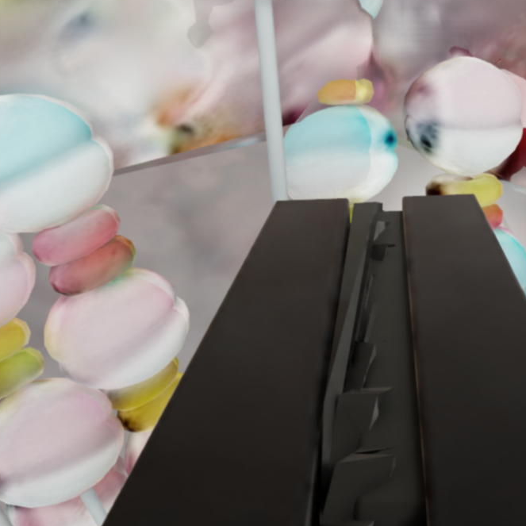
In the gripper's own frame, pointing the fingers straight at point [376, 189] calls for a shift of 0.1 centimetres to the left and 1.7 centimetres down.
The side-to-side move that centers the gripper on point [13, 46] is 7.6 centimetres to the left.
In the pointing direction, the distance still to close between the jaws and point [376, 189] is 12.6 centimetres.
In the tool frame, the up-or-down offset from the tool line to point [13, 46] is 1.7 centimetres up.
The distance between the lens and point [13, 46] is 18.2 centimetres.
